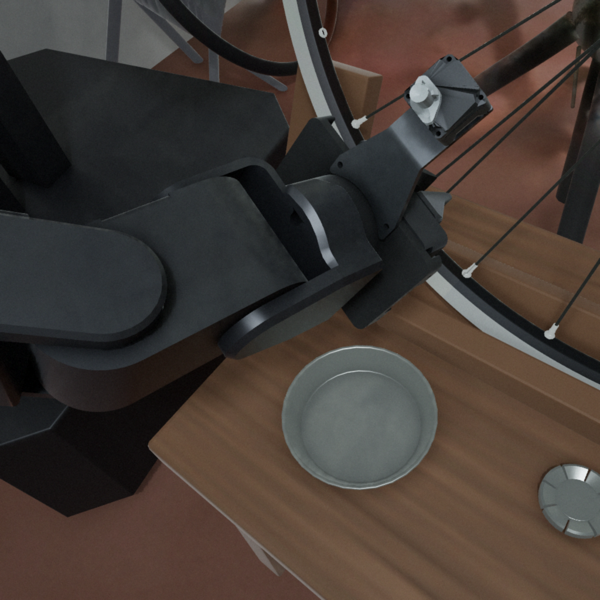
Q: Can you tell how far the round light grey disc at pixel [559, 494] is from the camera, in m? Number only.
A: 0.336
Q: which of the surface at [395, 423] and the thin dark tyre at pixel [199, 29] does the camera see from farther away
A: thin dark tyre at pixel [199, 29]
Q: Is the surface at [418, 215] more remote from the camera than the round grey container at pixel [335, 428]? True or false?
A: False.
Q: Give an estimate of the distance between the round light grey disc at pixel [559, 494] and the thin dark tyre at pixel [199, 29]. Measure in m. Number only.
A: 1.000
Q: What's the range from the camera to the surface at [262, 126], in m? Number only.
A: 0.792
